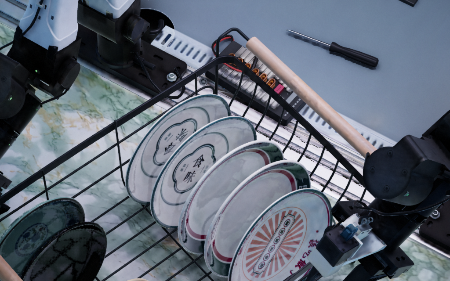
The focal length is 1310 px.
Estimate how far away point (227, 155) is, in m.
1.625
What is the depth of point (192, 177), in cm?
172.4
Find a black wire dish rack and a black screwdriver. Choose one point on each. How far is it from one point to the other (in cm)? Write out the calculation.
Black wire dish rack: at (327, 111), depth ≈ 164.2 cm
Black screwdriver: at (332, 47), depth ≈ 194.3 cm
Difference across the image ≈ 10.6 cm
Depth difference = 194.3 − 164.2 = 30.1 cm
Straight-line distance = √(difference across the image² + depth difference²) = √(10.6² + 30.1²) = 31.9 cm
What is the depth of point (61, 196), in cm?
178.8
